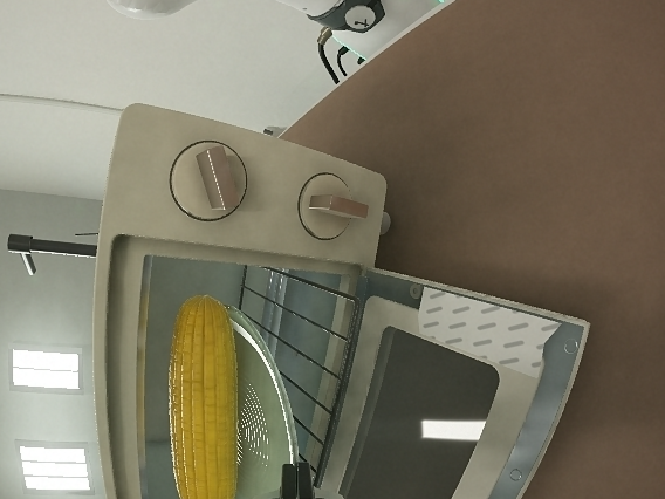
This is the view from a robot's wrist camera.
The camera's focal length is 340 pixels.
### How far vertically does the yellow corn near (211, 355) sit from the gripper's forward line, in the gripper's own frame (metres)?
0.057 up

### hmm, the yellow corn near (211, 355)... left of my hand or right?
left

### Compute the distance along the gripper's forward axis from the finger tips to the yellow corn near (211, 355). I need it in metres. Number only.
0.046

